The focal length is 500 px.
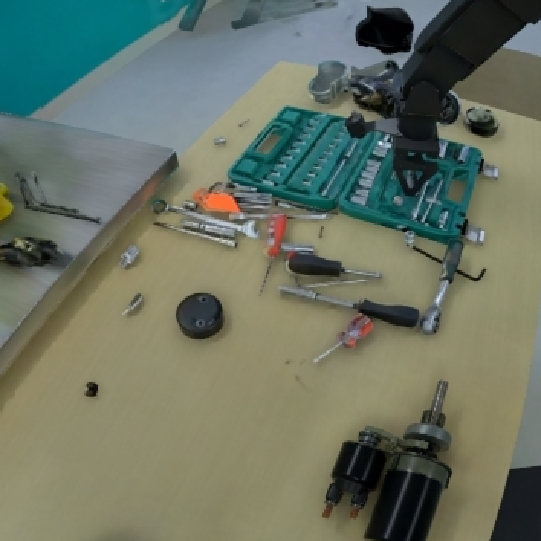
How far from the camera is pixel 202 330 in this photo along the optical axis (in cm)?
62.1

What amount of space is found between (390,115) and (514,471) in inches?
30.23

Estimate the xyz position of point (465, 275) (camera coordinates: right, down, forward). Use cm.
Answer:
(27.1, 0.8, 66.4)

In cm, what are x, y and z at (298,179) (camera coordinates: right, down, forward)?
(4.7, -14.9, 81.7)

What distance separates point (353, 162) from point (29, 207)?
53.7 centimetres

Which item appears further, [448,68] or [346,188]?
[346,188]

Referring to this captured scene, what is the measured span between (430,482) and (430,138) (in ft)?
1.556

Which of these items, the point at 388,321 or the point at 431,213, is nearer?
the point at 388,321

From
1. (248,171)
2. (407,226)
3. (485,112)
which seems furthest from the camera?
(485,112)

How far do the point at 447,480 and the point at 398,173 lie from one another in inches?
17.25

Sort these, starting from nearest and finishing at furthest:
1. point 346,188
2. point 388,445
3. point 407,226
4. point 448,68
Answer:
point 388,445 < point 448,68 < point 407,226 < point 346,188

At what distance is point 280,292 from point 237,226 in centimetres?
14.6

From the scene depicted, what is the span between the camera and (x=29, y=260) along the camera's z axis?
0.658m

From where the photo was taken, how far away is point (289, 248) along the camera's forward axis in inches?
27.92

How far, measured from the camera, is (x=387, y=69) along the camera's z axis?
98.0 centimetres

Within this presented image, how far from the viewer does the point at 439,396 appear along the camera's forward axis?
51.0 centimetres

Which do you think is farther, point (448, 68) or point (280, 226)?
point (280, 226)

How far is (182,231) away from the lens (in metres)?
0.756

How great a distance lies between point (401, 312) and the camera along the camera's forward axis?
1.991 ft

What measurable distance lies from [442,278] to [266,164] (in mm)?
363

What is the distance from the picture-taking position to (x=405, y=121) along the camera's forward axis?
0.676 m

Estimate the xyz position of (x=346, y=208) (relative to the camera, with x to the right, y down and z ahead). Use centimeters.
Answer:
(11.4, -9.3, 74.9)

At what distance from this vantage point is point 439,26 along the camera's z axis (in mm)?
549
